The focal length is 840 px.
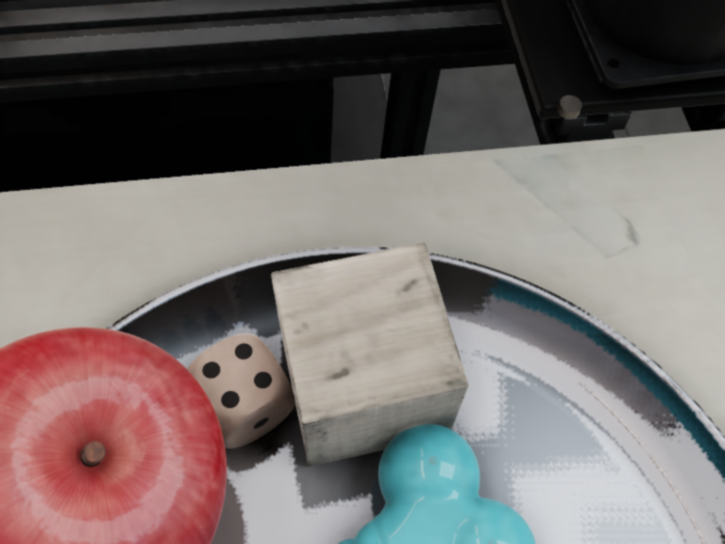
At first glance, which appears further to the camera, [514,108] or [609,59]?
[514,108]

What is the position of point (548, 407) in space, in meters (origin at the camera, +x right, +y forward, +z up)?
(0.064, 0.290, -0.047)

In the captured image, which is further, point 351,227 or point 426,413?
point 351,227

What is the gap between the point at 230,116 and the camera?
2.226 feet

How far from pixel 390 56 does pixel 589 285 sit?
0.563ft

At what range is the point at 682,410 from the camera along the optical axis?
0.908 ft

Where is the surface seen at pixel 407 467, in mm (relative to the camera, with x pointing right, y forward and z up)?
(13, 248, -58)

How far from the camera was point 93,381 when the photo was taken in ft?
0.690

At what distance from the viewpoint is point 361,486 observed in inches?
10.76

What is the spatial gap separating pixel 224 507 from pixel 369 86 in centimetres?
80.4

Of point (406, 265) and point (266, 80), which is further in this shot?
point (266, 80)

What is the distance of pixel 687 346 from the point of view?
308 mm

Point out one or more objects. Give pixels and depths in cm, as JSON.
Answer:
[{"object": "plain wooden cube", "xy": [361, 357], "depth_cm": 24.0}]

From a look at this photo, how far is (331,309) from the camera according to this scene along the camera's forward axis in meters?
0.247

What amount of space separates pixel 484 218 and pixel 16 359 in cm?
18.4

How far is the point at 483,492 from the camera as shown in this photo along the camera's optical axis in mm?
275

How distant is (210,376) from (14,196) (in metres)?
0.122

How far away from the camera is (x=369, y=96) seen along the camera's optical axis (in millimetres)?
1005
